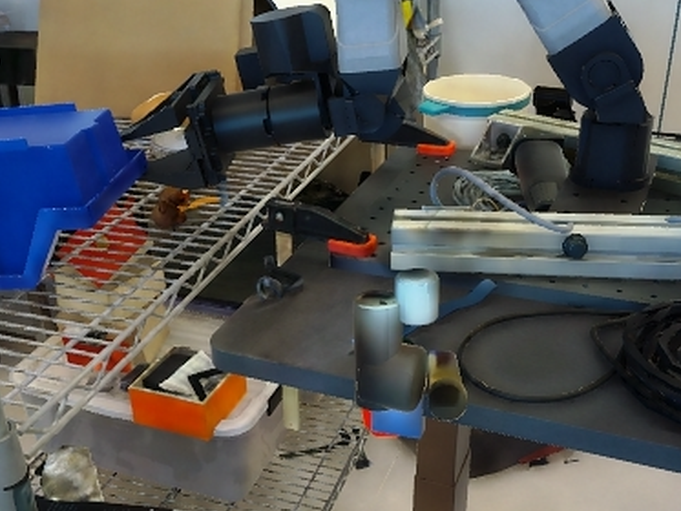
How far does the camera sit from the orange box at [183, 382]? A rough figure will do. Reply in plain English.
It's roughly 4ft from the lens.
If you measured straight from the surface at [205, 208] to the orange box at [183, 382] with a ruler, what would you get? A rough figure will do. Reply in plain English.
Straight line: 3ft.
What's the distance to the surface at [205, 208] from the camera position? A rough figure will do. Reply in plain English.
7ft from the camera.
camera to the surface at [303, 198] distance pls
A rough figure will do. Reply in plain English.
Around 6ft.
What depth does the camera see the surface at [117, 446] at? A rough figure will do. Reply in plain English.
5ft from the camera.
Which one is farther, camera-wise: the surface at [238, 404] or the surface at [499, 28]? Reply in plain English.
That's the surface at [499, 28].
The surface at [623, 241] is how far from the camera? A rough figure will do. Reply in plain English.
The surface at [623, 241] sits about 2ft away.
